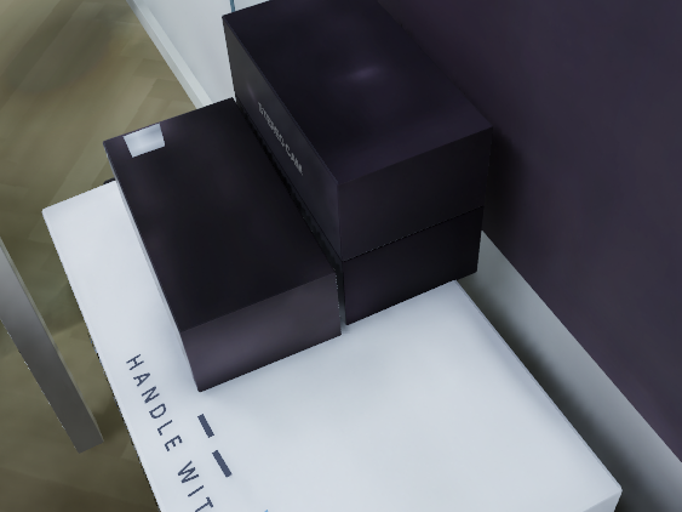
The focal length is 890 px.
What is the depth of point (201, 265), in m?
0.600
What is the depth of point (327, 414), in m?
0.599
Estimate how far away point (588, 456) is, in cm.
56.1
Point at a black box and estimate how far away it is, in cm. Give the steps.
Location: (316, 52)
Endpoints: (277, 158), (432, 59)
Apparent span = sqrt((432 - 277)**2 + (158 - 59)**2) = 184 px
Actual span ~ 13.0 cm
Distance = focal length * actual span / apparent span = 890 * 13.0 / 184 = 62.9 cm
